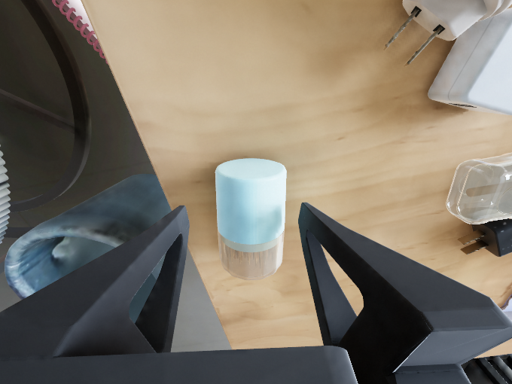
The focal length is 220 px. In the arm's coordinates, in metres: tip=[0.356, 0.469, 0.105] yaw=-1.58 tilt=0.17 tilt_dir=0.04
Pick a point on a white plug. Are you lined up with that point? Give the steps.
White plug: pixel (463, 12)
Where the gripper would land: (243, 200)
Offset right in the image ≈ 0.088 m
Offset up in the image ≈ 0.085 m
Image right, in the arm's axes = (cos(yaw), sin(yaw)) = (cos(-1.58), sin(-1.58)) = (-0.009, -1.000)
Image up, in the arm's axes = (-sin(yaw), cos(yaw)) = (1.000, -0.009)
Move = offset right × image right + offset up × image up = 0.088 × (-0.009, -1.000) + 0.085 × (1.000, -0.009) = (0.084, -0.089) m
Target = tip + move = (0.356, 0.469) + (0.084, -0.089) = (0.440, 0.380) m
Length of the move = √(0.084² + (-0.089)²) = 0.122 m
Lined up (within 0.02 m)? 0.122 ≥ 0.02, so no
